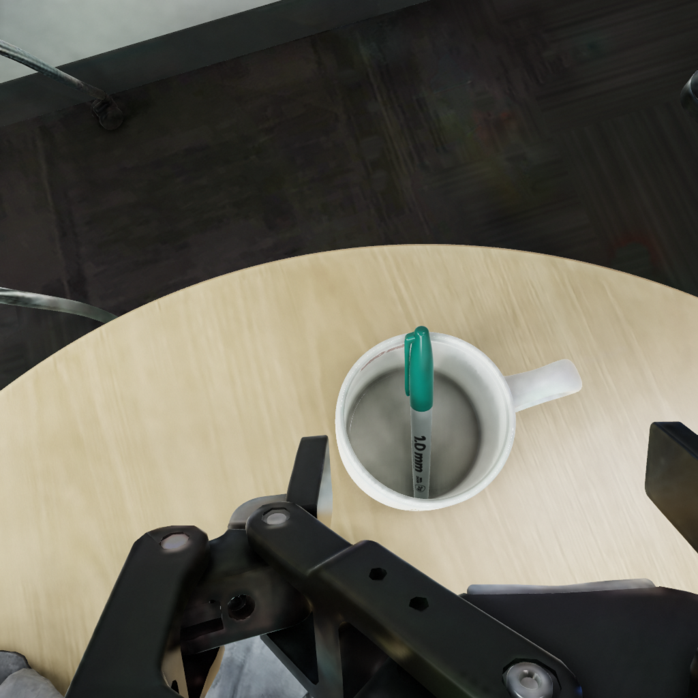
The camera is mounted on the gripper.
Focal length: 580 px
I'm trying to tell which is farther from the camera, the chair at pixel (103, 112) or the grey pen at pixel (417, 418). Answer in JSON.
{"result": "chair"}
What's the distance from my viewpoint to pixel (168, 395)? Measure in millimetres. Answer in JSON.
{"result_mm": 398}
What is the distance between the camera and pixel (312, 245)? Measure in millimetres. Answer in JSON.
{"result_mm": 1237}
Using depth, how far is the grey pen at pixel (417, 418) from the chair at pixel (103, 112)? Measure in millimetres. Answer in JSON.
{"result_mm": 1259}
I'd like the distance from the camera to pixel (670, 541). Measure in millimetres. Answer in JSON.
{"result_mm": 363}
